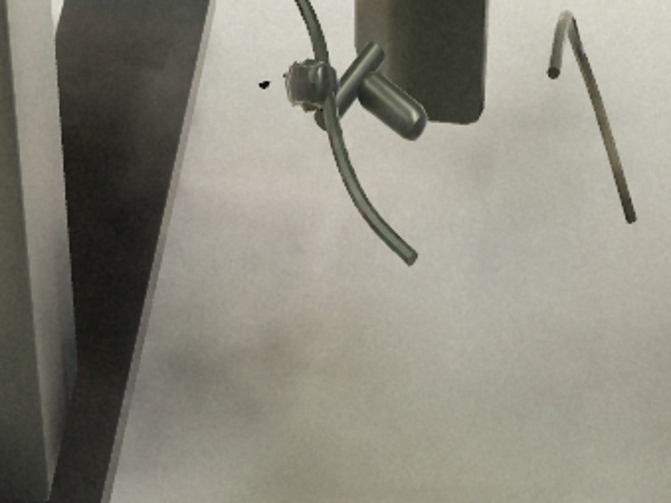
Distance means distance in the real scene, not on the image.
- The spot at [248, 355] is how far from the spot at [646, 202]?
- about 0.7 feet
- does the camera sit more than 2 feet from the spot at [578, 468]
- yep
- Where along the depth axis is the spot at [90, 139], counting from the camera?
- about 4.8 feet
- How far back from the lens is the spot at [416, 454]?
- about 4.6 feet
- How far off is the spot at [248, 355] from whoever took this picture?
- about 4.8 feet
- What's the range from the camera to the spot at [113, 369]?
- about 4.6 feet
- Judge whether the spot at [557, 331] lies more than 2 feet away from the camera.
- yep
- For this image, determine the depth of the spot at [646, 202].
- about 4.9 feet
